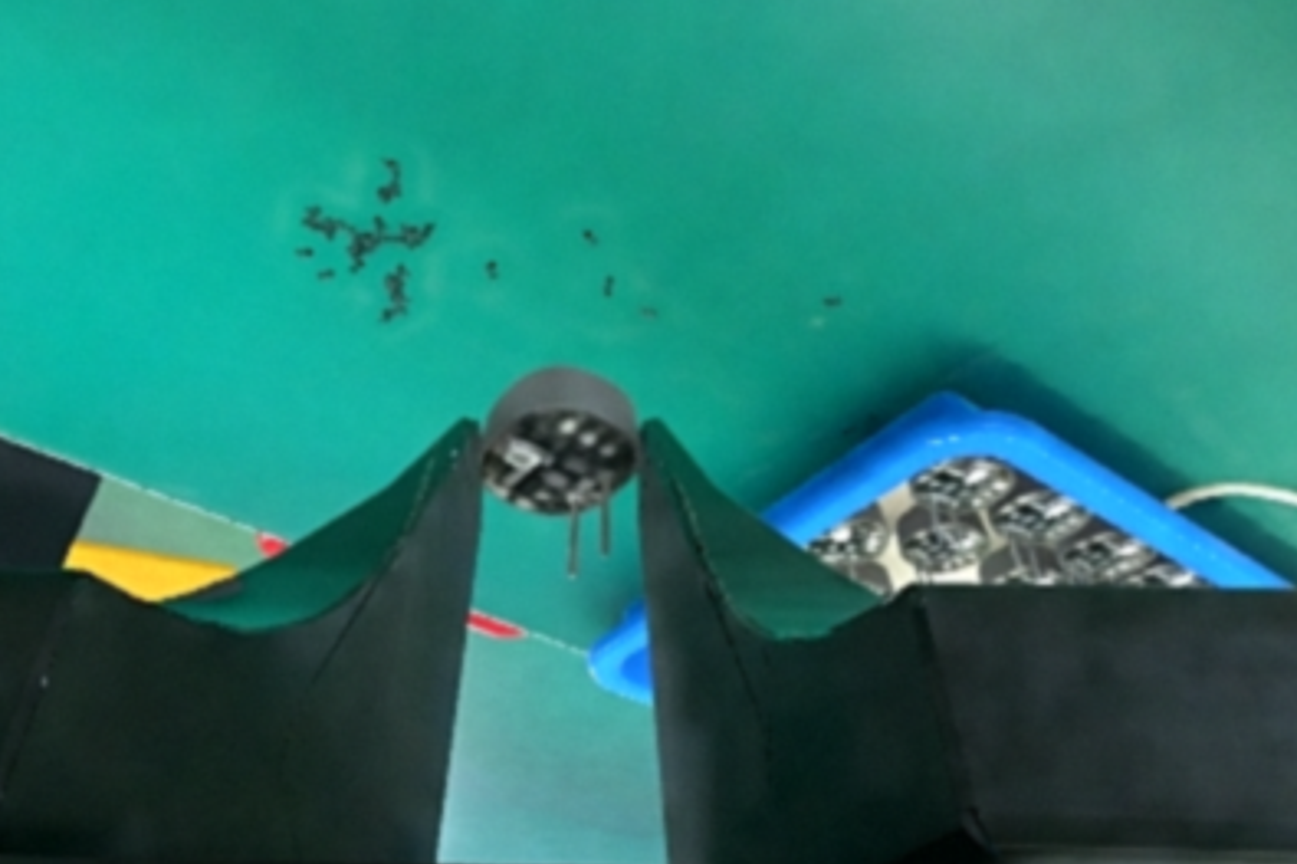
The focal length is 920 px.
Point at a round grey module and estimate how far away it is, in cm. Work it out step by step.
Pixel: (563, 468)
Edges: (515, 509), (632, 401)
Span in pixels = √((632 - 515)² + (509 - 401)²) = 159 px
Real span ≈ 2.8 cm
Depth = focal length · real span / span in pixels = 920 · 2.8 / 159 = 16.2 cm
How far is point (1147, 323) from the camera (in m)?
0.228
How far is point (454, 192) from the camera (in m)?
0.206
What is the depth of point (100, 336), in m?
0.245
